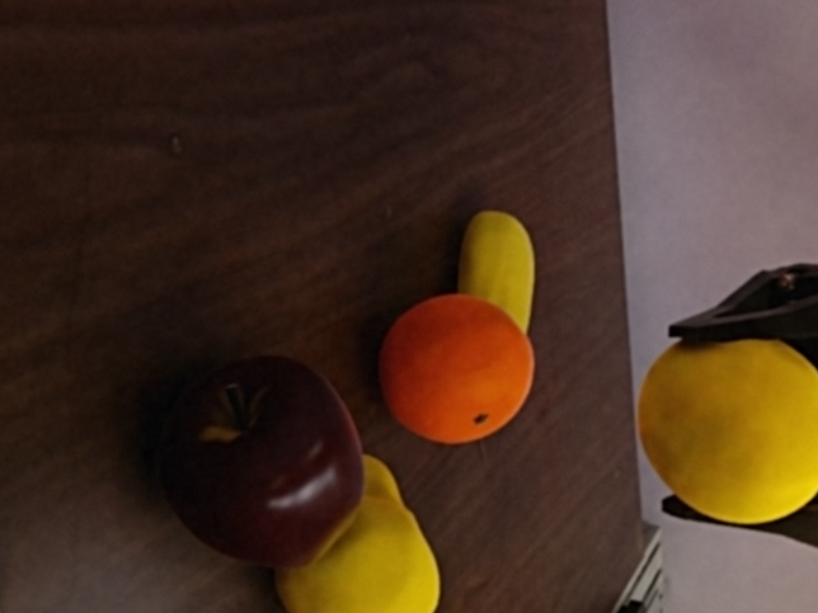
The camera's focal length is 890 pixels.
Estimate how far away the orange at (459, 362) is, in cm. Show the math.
Actual span ≈ 7.2 cm
Edge pixels: (400, 422), (509, 314)
Span in pixels = √((509 - 400)² + (422 - 314)²) = 153 px
Distance from the camera = focal length · actual span / span in pixels = 890 · 7.2 / 153 = 41.9 cm
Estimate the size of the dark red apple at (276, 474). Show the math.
Actual span ≈ 7.5 cm
Edge pixels: (189, 387), (339, 536)
Span in pixels = √((339 - 189)² + (536 - 387)²) = 211 px
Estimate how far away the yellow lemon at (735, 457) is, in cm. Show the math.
Actual span ≈ 6.0 cm
Edge pixels: (735, 521), (737, 341)
Span in pixels = √((737 - 735)² + (521 - 341)²) = 180 px
Distance from the camera = focal length · actual span / span in pixels = 890 · 6.0 / 180 = 29.7 cm
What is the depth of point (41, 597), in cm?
28.8
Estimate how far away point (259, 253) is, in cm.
36.8
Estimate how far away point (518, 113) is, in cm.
56.5
